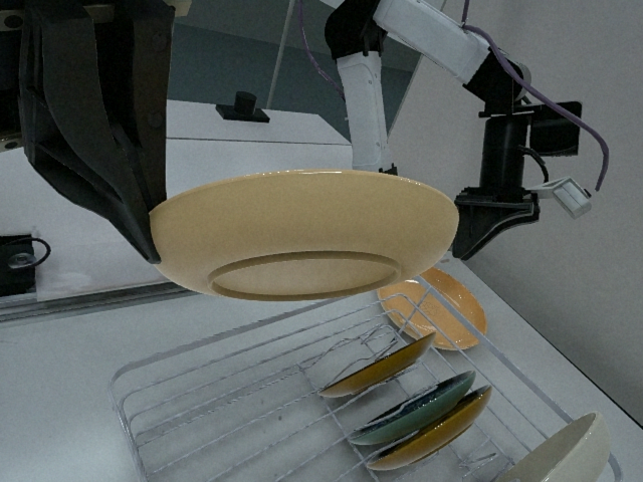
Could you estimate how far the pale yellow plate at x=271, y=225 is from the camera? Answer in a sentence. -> From the lens, the pale yellow plate at x=271, y=225 is about 173mm away.
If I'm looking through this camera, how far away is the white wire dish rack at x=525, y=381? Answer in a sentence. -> The estimated depth of the white wire dish rack at x=525, y=381 from the camera is 451mm.
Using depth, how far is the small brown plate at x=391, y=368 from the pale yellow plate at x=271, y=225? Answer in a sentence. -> Measured point to point, the small brown plate at x=391, y=368 and the pale yellow plate at x=271, y=225 are 269mm apart.
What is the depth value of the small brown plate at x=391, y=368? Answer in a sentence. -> The distance between the lens and the small brown plate at x=391, y=368 is 388mm.
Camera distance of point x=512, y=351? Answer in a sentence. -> Looking through the camera, point x=512, y=351 is about 661mm away.
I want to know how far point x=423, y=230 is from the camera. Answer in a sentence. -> From where the picture was taken, point x=423, y=230 is about 197mm away.
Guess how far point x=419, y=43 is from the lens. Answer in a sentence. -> Seen from the camera, point x=419, y=43 lies at a depth of 566mm.
